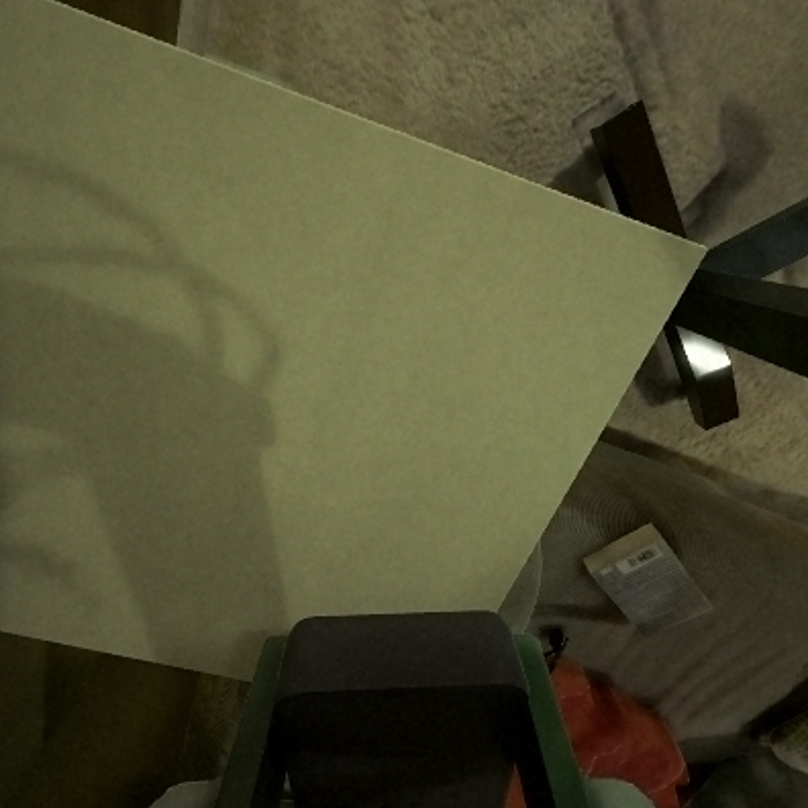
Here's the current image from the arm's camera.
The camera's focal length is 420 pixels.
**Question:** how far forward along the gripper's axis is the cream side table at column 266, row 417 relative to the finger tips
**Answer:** about 72 millimetres

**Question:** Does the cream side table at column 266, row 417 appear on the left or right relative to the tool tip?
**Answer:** left

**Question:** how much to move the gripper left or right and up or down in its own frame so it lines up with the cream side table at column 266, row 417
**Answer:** 50 millimetres left; 29 millimetres up

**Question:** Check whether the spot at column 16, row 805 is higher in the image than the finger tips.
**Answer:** no

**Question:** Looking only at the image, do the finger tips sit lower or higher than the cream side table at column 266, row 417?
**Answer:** lower

